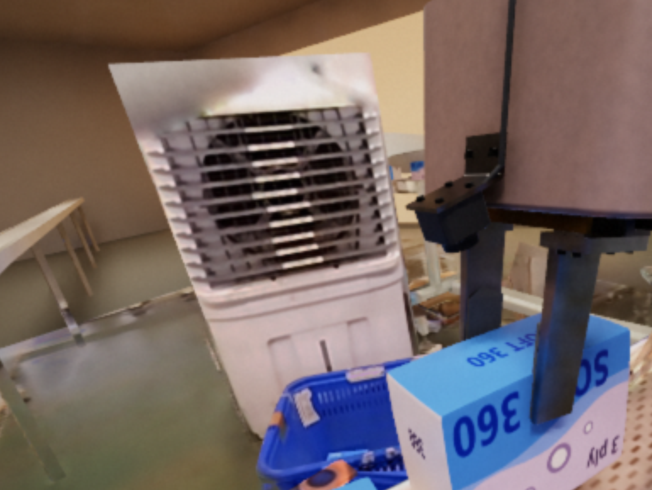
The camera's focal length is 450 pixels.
Question: Is it the case that the spot at (400, 289) lies farther from the camera than the spot at (539, 60)? Reply YES or NO.
Answer: YES

Question: What distance is the air cooler near (288, 258) from the camera at? A rough figure will do.
Answer: Maybe 155 centimetres.

Question: Which would the camera see as farther away: the spot at (449, 107) or the spot at (292, 348)?
Answer: the spot at (292, 348)

Question: At what distance from the camera does the spot at (561, 319) appear? A rough figure will do.
Answer: Approximately 18 centimetres.

